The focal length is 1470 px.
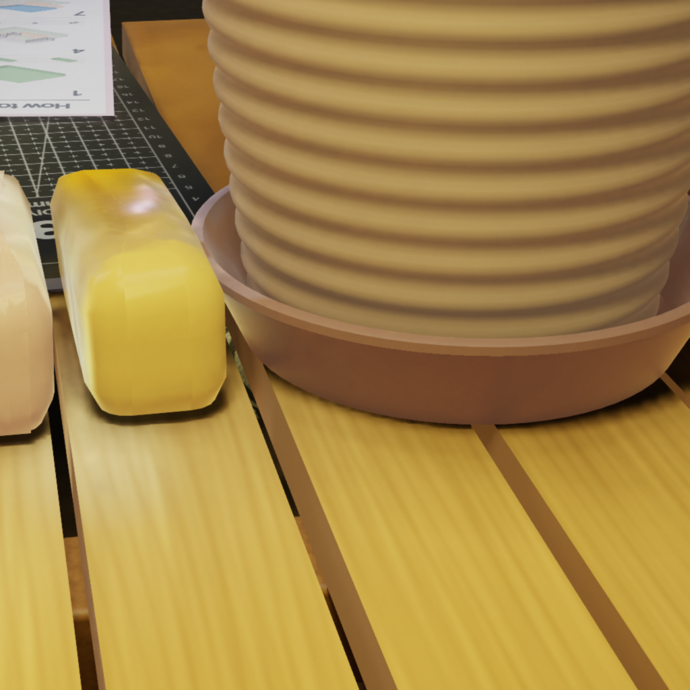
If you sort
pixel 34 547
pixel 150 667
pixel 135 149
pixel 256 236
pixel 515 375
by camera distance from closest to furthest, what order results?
pixel 150 667 → pixel 34 547 → pixel 515 375 → pixel 256 236 → pixel 135 149

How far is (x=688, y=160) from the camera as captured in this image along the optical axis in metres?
0.31

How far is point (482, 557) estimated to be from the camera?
10.70 inches

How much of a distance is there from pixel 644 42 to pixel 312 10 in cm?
6.4

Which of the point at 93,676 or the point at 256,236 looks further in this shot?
the point at 256,236

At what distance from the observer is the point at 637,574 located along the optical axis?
26.8 centimetres

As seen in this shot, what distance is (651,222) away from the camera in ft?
1.03

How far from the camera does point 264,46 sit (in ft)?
0.96

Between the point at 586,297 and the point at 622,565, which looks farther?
the point at 586,297

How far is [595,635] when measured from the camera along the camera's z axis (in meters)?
0.25

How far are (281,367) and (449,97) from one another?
7.9 centimetres

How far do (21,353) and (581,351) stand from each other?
0.11 meters

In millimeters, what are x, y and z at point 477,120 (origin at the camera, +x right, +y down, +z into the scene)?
(25, -43, 282)

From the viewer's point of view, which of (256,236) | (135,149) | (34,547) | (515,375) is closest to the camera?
(34,547)

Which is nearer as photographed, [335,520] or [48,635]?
[48,635]

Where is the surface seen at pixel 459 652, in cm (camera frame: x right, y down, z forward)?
(1.9, 5.1, 24.6)

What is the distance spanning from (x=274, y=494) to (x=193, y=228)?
8.5cm

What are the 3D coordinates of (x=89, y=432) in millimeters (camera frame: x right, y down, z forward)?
(-53, 18, 308)

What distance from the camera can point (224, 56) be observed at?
1.022ft

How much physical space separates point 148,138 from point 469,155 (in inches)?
8.25

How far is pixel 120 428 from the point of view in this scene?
1.020ft

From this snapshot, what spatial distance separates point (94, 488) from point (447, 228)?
0.09 metres

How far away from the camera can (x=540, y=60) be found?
0.28m
